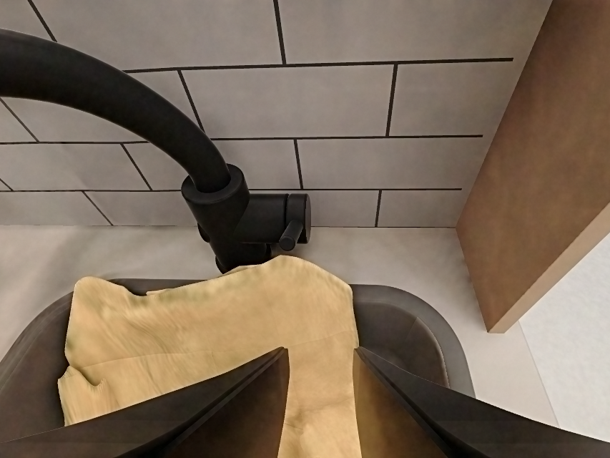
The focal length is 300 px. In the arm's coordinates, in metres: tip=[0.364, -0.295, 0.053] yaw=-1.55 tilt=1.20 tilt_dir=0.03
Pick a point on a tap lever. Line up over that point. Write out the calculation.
Tap lever: at (293, 215)
Where the gripper would land: (332, 422)
Offset right in the image ~ -0.016 m
Offset up in the image ~ 0.078 m
Image right, in the arm's axes = (cos(yaw), sin(yaw)) = (cos(-1.55), sin(-1.55)) = (0.021, -1.000)
Image up, in the arm's axes = (-sin(yaw), cos(yaw)) = (1.000, 0.021)
Move = offset right * image right + offset up * image up = -0.016 * (0.021, -1.000) + 0.078 * (1.000, 0.021) = (0.078, 0.018) m
Target = tip + move = (0.364, -0.295) + (0.078, 0.018) = (0.442, -0.277) m
Distance to move = sqrt(0.078**2 + 0.018**2) = 0.080 m
Already lined up (within 0.02 m)? 0.080 >= 0.02, so no
